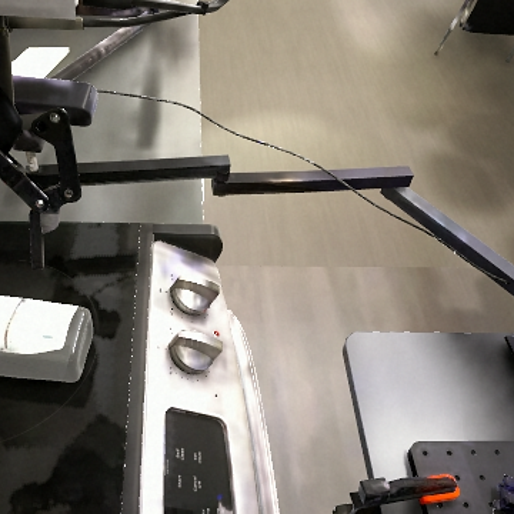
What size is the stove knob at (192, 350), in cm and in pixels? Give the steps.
Real size ≈ 5.3 cm
Endpoints: (171, 340), (213, 361)
Size in pixels = √((213 − 171)² + (361 − 340)²) = 47 px
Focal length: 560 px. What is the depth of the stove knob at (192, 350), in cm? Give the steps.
Depth = focal length × real size ÷ size in pixels = 560 × 5.3 ÷ 47 = 63.1 cm
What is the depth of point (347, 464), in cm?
148.0
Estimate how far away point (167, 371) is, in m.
0.592
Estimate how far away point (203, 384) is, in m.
0.607
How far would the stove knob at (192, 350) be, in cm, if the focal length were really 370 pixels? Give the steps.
Depth = focal length × real size ÷ size in pixels = 370 × 5.3 ÷ 47 = 41.7 cm
